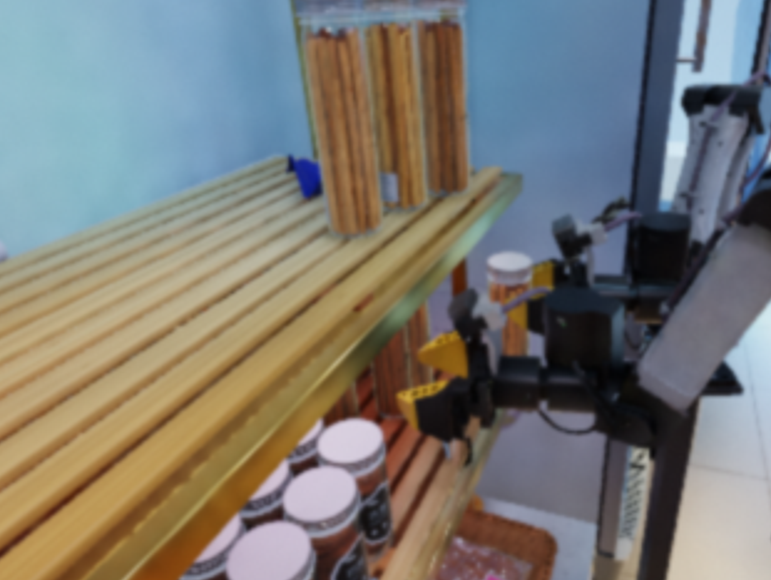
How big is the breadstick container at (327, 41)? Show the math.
True span ≈ 18.6 cm
Opposite edges: (330, 15), (358, 238)
Apparent span = √((358 − 330)² + (238 − 15)²) = 225 px
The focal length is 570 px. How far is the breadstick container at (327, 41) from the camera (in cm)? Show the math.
Distance from the camera = focal length × true span ÷ apparent span = 570 × 18.6 ÷ 225 = 47.1 cm
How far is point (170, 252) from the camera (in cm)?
54.1
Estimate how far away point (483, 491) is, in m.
1.484
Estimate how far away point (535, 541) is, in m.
1.000
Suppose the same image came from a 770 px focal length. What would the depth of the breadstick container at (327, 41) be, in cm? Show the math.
Distance from the camera = focal length × true span ÷ apparent span = 770 × 18.6 ÷ 225 = 63.7 cm
